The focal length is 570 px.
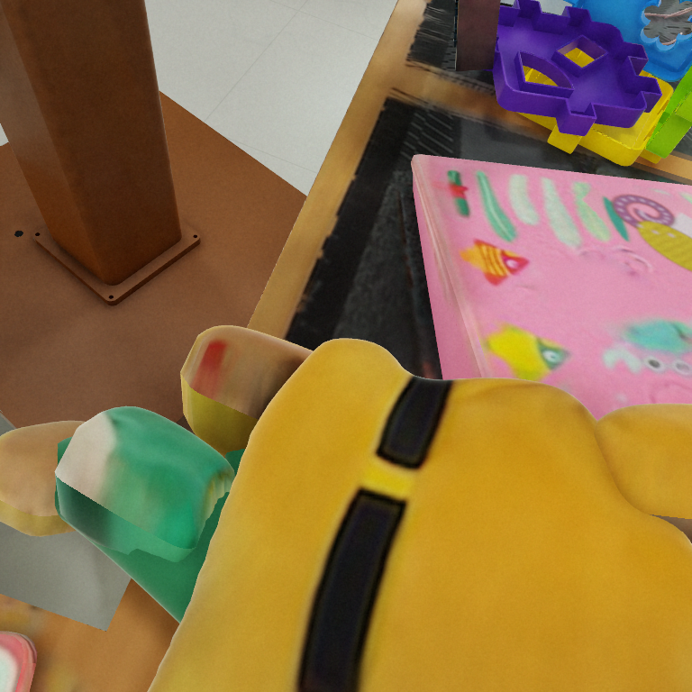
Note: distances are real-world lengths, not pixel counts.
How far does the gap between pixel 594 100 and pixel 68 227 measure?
64.7cm

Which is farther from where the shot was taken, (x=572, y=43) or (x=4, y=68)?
(x=4, y=68)

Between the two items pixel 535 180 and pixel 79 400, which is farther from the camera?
pixel 79 400

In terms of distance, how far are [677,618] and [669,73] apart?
0.424 m

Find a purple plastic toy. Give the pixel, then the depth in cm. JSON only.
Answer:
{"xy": [547, 36], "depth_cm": 40.0}

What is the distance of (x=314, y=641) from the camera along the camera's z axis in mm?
129

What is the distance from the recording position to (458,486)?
0.468 ft

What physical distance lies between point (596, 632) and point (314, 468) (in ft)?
0.244

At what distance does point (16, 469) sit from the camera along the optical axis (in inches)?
7.48

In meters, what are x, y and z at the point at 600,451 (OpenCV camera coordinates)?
(0.065, 0.027, 0.146)

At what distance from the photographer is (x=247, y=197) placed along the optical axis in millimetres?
944

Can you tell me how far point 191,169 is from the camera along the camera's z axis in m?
0.957

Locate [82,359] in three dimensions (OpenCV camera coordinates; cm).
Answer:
(-35.2, 1.9, 75.8)

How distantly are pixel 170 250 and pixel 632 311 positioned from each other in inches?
28.72

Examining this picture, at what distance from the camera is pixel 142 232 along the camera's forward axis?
78.2 centimetres

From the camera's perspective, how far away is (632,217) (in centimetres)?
30.7

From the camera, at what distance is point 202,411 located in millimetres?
209

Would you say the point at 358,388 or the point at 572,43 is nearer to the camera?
the point at 358,388
